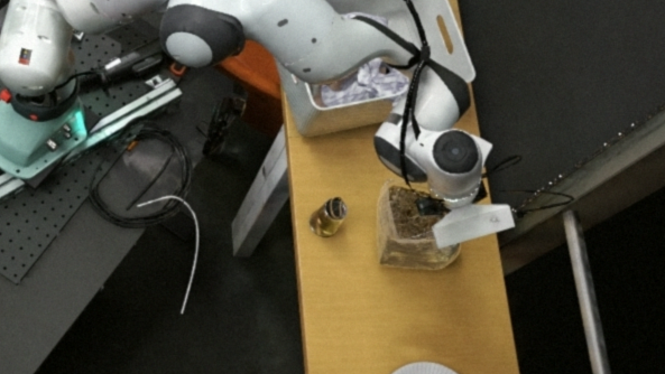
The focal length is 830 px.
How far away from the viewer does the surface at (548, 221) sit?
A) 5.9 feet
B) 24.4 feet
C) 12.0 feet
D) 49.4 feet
A) 5.9 feet
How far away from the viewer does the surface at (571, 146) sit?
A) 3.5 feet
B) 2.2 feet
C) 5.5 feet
C) 5.5 feet
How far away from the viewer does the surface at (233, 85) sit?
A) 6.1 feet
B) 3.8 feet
A) 6.1 feet
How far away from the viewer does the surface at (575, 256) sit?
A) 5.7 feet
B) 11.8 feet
A) 5.7 feet
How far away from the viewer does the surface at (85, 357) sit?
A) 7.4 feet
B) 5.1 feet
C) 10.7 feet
A) 7.4 feet
